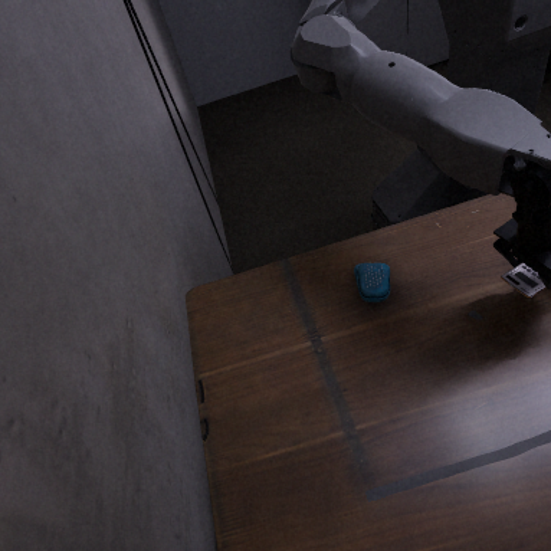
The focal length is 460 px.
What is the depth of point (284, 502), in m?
0.66
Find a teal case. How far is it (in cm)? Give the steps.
Position in the image: (377, 282)
Edges: (356, 282), (389, 282)
Span in pixels = 389 - 356 = 33 px
Actual span ~ 5.9 cm
Depth = focal length * actual span / span in pixels = 460 * 5.9 / 33 = 82.2 cm
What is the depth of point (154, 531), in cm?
47.3
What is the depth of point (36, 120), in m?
0.50
